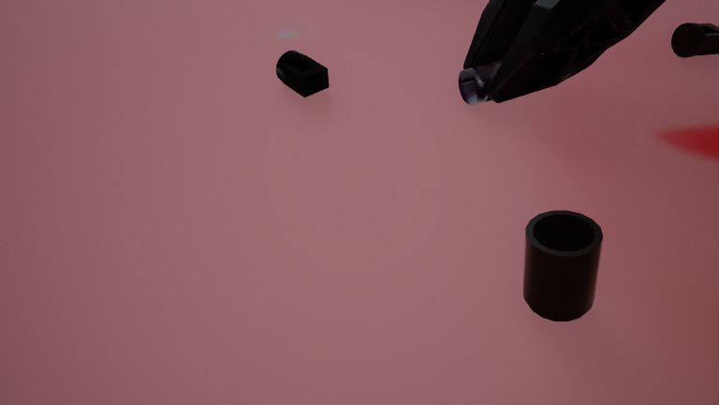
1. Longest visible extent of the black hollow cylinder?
End to end, the black hollow cylinder spans about 2.3 centimeters.
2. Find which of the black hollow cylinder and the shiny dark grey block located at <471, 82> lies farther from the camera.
From the camera's viewpoint, the farther of the black hollow cylinder and the shiny dark grey block located at <471, 82> is the shiny dark grey block.
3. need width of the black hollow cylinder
Measured across, the black hollow cylinder comes to 1.4 centimeters.
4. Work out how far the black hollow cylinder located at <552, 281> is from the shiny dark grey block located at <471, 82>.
As the crow flies, the black hollow cylinder located at <552, 281> to the shiny dark grey block located at <471, 82> is 8.8 centimeters.
